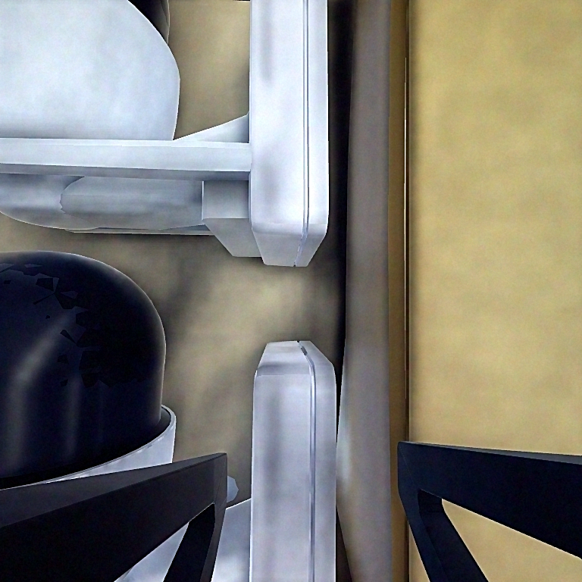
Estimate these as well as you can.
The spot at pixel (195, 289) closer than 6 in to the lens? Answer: No
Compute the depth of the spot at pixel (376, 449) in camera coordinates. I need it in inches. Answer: 5.2 in
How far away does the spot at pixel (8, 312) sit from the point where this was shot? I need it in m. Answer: 0.113 m
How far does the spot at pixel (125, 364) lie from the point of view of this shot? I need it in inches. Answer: 5.3 in
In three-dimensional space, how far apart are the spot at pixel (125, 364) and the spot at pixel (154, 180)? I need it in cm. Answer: 8.1 cm
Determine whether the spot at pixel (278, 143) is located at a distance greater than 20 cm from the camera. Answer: No
